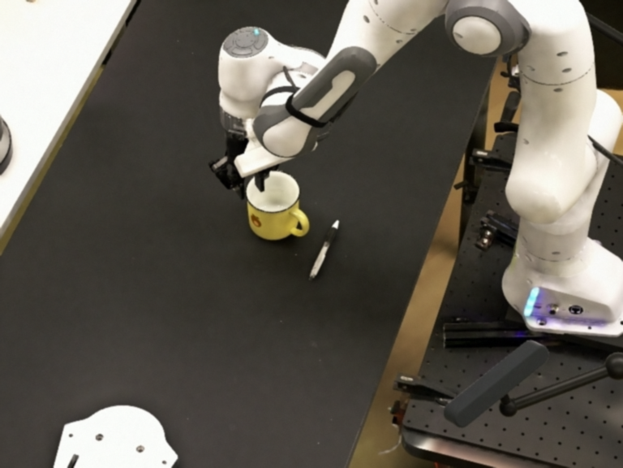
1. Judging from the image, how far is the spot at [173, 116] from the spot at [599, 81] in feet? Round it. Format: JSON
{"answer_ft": 5}
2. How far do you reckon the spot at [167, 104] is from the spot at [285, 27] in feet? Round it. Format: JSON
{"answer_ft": 1}
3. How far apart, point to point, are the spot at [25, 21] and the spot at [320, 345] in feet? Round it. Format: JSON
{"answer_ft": 3}
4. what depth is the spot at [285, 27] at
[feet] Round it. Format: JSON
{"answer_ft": 12}
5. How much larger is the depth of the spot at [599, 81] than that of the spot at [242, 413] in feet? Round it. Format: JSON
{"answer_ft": 5}
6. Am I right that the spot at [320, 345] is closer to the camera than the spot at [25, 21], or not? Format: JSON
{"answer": true}
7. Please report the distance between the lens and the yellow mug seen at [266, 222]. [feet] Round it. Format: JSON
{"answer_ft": 10}
